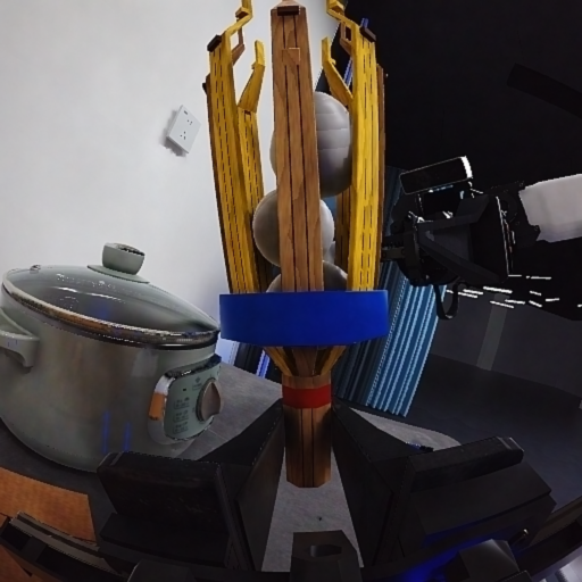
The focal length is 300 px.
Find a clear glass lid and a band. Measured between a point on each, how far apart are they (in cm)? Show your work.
Clear glass lid: pixel (139, 313), depth ≈ 20.3 cm
Band: pixel (367, 308), depth ≈ 9.4 cm
Gap in the image plane ≈ 13.7 cm
Depth gap = 20.3 − 9.4 = 10.9 cm
Total distance = √(gap in the image plane² + depth gap²) = √(13.7² + 10.9²) = 17.5 cm
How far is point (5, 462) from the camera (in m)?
0.136
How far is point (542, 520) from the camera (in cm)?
3.2
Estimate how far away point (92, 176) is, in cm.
43.3
